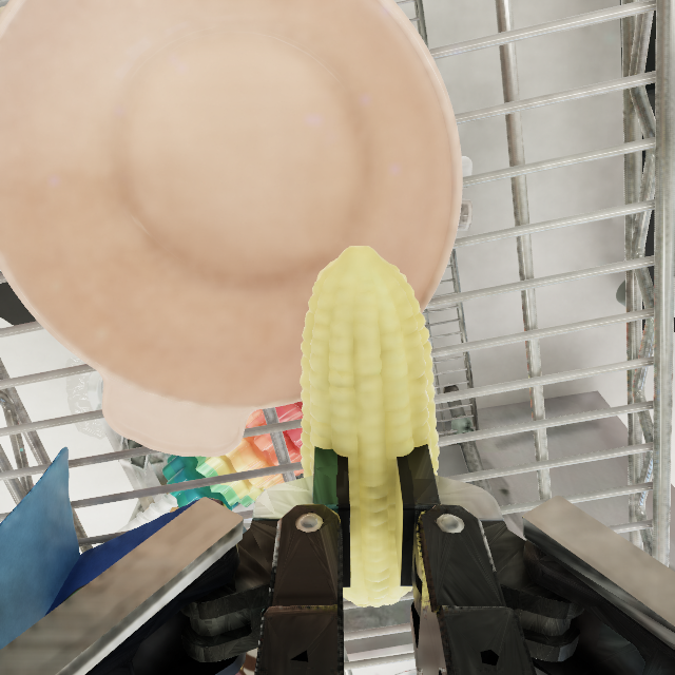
<question>What's the range from the camera to pixel [158, 78] (mm)? Leave out the unit.</question>
<answer>184</answer>
<question>What's the range from the camera to pixel [331, 44] (mm)? Leave out the unit.</question>
<answer>176</answer>
<question>What's the range from the camera to pixel [66, 281] (mm)? Leave out the unit.</question>
<answer>180</answer>
<question>What's the range from the camera to pixel [193, 95] (mm)? Leave out the unit.</question>
<answer>186</answer>
<question>What's the range from the camera to pixel [34, 436] (mm)? Leave out the unit.</question>
<answer>277</answer>
<question>What's the range from the camera to pixel [107, 580] (mm)? Leave out the unit.</question>
<answer>95</answer>
